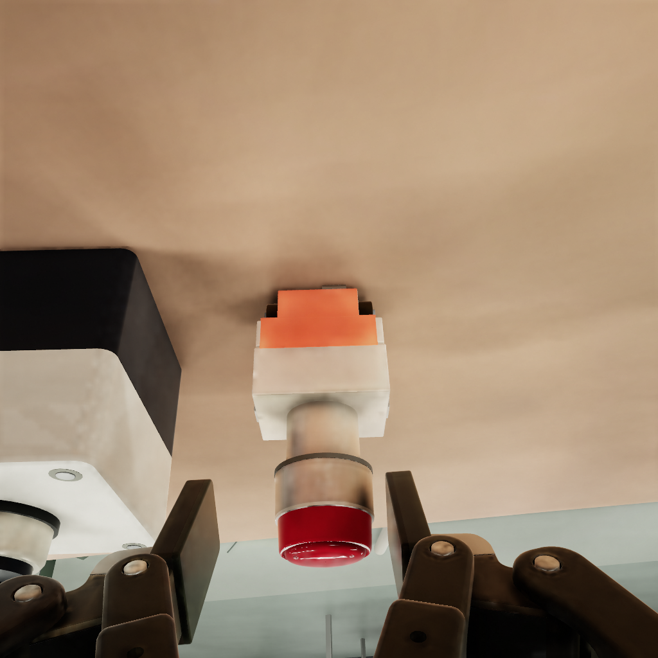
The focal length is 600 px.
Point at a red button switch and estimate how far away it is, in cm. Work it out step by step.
Location: (319, 378)
Edges: (311, 289), (338, 566)
Span in pixels = sqrt((338 - 311)**2 + (566 - 289)**2) = 278 px
Actual span ~ 7.9 cm
Depth = focal length * actual span / span in pixels = 600 * 7.9 / 278 = 17.1 cm
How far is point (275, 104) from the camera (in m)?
0.135
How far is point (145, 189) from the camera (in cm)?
15.4
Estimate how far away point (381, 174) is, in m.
0.152
